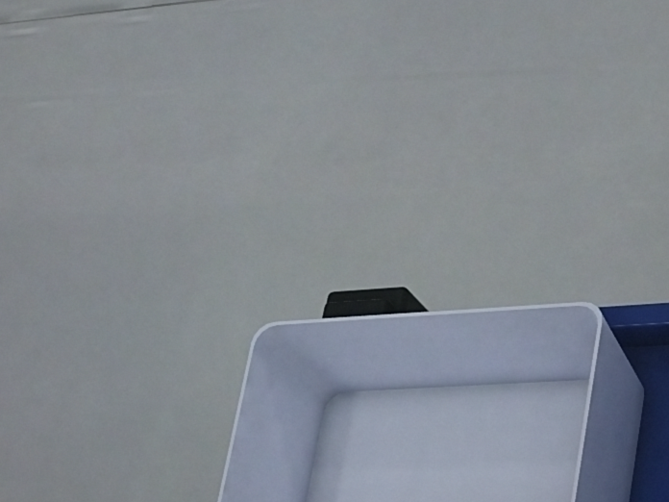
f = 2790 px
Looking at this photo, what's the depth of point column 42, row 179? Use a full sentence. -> The camera sees point column 42, row 179 at a depth of 9.4 feet.
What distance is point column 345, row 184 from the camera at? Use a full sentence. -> Looking through the camera, point column 345, row 184 is about 8.8 feet away.
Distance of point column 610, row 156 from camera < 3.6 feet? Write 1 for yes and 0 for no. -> 0
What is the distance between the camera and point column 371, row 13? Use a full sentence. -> The camera is separated from point column 371, row 13 by 9.1 feet.
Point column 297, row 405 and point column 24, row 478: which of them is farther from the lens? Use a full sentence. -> Looking at point column 297, row 405 and point column 24, row 478, the one further back is point column 24, row 478.
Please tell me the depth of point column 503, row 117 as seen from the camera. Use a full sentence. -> Seen from the camera, point column 503, row 117 lies at a depth of 8.6 feet.
